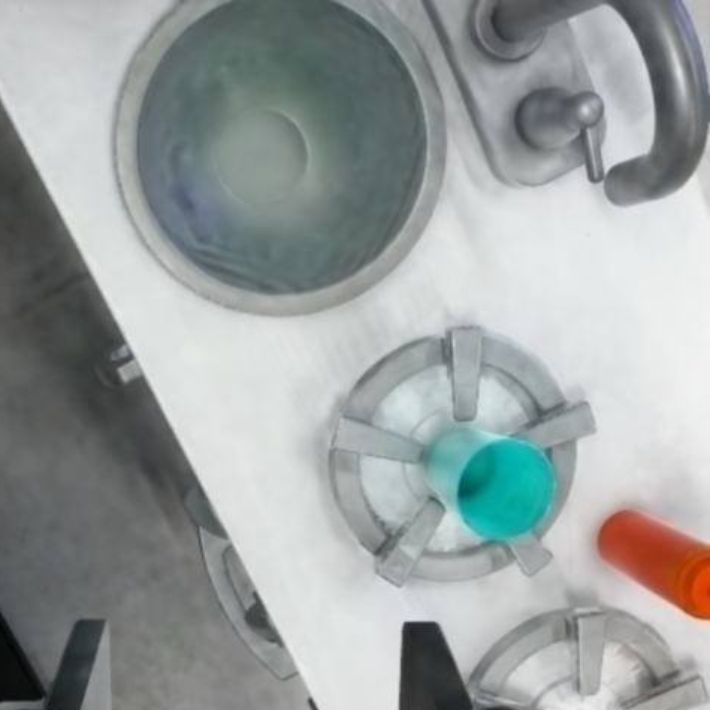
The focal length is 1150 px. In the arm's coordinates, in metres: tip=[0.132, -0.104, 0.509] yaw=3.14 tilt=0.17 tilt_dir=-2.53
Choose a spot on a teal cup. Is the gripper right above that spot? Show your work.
Teal cup: pixel (488, 474)
Where the gripper would land: (127, 370)
Error right in the picture ≈ 0.179 m
Error up in the picture ≈ -0.043 m
Picture right, in the arm's axes = (cos(yaw), sin(yaw)) = (cos(3.14), sin(3.14)) = (-1.000, 0.002)
Picture up, in the arm's axes = (-sin(yaw), cos(yaw)) = (-0.002, -1.000)
Move = error right × picture right + error up × picture up = 0.179 × (-1.000, 0.002) + (-0.043) × (-0.002, -1.000) = (-0.179, 0.043) m
Target = tip + move = (0.132, -0.104) + (-0.179, 0.043) = (-0.047, -0.061) m
Length of the move = √((-0.179)² + 0.043²) = 0.184 m
Lined up (within 0.02 m)? 0.184 ≥ 0.02, so no
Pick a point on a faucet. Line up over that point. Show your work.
Faucet: pixel (676, 87)
Where the gripper would land: (127, 370)
Error right in the picture ≈ 0.188 m
Error up in the picture ≈ 0.131 m
Picture right, in the arm's axes = (cos(yaw), sin(yaw)) = (cos(3.14), sin(3.14)) = (-1.000, 0.002)
Picture up, in the arm's axes = (-sin(yaw), cos(yaw)) = (-0.002, -1.000)
Move = error right × picture right + error up × picture up = 0.188 × (-1.000, 0.002) + 0.131 × (-0.002, -1.000) = (-0.188, -0.131) m
Target = tip + move = (0.132, -0.104) + (-0.188, -0.131) = (-0.056, -0.235) m
Length of the move = √((-0.188)² + (-0.131)²) = 0.229 m
Lined up already (within 0.02 m)? 0.229 ≥ 0.02, so no
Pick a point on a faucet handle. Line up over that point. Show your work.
Faucet handle: pixel (580, 114)
Where the gripper would land: (127, 370)
Error right in the picture ≈ 0.195 m
Error up in the picture ≈ 0.132 m
Picture right, in the arm's axes = (cos(yaw), sin(yaw)) = (cos(3.14), sin(3.14)) = (-1.000, 0.002)
Picture up, in the arm's axes = (-sin(yaw), cos(yaw)) = (-0.002, -1.000)
Move = error right × picture right + error up × picture up = 0.195 × (-1.000, 0.002) + 0.132 × (-0.002, -1.000) = (-0.195, -0.132) m
Target = tip + move = (0.132, -0.104) + (-0.195, -0.132) = (-0.063, -0.236) m
Length of the move = √((-0.195)² + (-0.132)²) = 0.235 m
Lined up already (within 0.02 m)? 0.235 ≥ 0.02, so no
